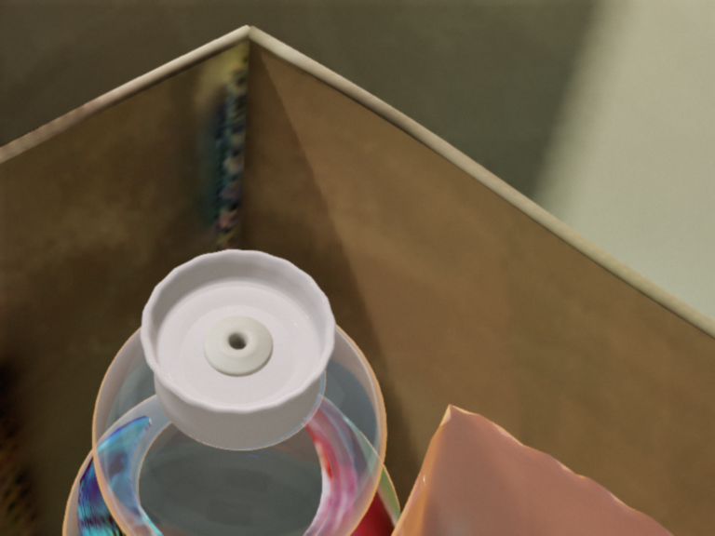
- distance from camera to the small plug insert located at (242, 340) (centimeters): 48.2
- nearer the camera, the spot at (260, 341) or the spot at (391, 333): spot at (260, 341)
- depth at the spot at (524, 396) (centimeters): 53.2
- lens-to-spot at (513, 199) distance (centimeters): 48.2
